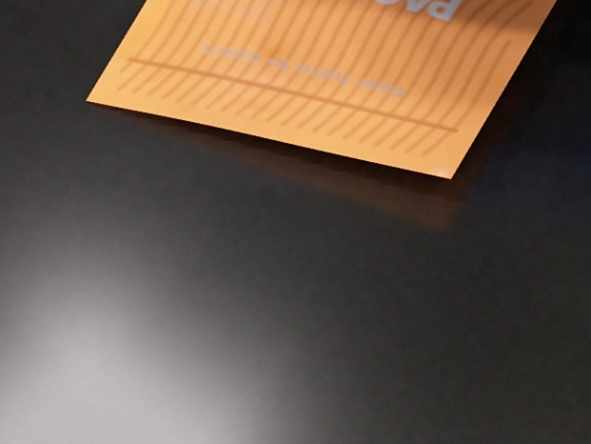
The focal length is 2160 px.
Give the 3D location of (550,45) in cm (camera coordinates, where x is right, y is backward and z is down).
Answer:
(7.0, -59.6, -4.9)

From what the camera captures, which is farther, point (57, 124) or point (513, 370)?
point (57, 124)

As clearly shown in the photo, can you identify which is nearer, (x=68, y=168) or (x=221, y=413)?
(x=221, y=413)

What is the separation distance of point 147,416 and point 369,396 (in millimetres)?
55

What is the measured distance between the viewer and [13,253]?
0.55 metres

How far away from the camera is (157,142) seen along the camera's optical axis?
575 millimetres

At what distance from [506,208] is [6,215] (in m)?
0.13

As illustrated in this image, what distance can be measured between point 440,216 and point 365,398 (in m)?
0.06

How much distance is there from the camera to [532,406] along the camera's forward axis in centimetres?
53.2

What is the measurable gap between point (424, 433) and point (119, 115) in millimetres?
124

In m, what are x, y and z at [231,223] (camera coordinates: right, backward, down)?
(-0.017, -0.561, 0.000)

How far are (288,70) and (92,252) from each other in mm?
74

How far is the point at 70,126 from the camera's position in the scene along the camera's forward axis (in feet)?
1.89

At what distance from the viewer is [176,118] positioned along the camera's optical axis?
57.9cm

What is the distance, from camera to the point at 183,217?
56.1cm

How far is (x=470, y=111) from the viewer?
1.864 ft

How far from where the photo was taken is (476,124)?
1.855ft

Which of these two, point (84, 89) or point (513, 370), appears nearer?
point (513, 370)

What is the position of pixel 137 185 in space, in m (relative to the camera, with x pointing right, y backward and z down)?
(-0.041, -0.567, -0.010)

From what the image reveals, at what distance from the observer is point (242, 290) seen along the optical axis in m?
0.55
